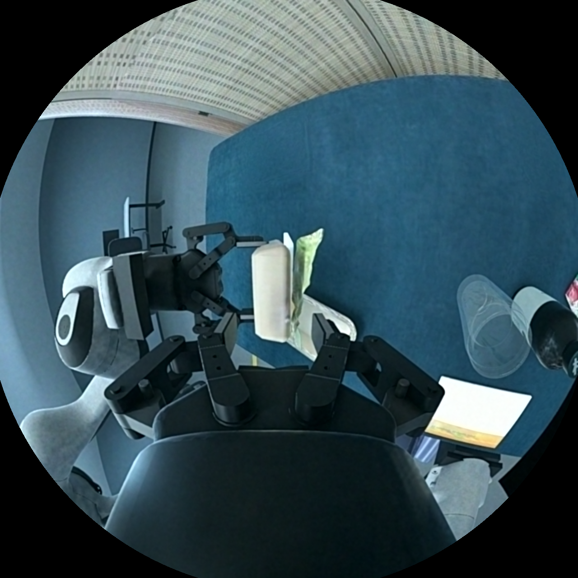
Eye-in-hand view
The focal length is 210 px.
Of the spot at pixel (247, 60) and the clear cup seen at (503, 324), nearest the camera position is the clear cup seen at (503, 324).
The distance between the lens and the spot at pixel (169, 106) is 37.0 centimetres.
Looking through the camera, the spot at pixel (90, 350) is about 15.9 centimetres away.
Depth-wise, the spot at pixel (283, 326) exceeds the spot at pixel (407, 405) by 12.2 centimetres.
